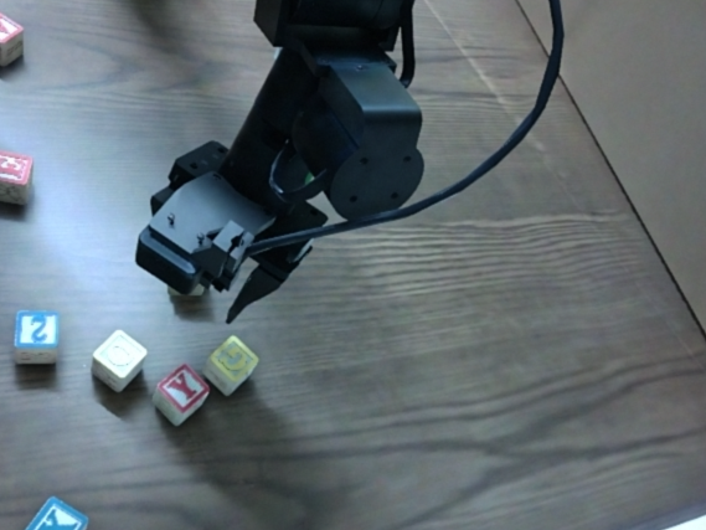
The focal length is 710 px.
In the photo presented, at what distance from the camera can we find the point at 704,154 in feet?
2.679

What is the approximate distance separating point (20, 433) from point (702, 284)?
2.378ft

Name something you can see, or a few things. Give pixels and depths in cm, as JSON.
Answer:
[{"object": "cube", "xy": [35, 338], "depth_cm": 52.1}]

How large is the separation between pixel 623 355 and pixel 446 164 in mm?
287

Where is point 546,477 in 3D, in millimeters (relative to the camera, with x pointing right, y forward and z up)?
(178, 659, -195)

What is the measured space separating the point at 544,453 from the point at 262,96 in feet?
1.423

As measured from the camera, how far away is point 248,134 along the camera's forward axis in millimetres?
447

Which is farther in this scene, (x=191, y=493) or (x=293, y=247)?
(x=191, y=493)

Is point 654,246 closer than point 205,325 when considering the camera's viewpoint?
No

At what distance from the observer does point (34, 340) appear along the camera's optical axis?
0.520 metres

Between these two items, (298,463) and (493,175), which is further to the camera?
(493,175)

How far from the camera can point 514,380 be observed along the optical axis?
0.703 meters

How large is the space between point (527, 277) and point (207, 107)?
1.275ft

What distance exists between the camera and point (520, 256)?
794 millimetres

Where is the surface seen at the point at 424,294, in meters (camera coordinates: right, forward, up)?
(0.072, 0.717, -0.030)

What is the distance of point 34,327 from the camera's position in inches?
20.70

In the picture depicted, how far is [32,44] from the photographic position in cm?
69.7

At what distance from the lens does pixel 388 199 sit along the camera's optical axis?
1.313ft
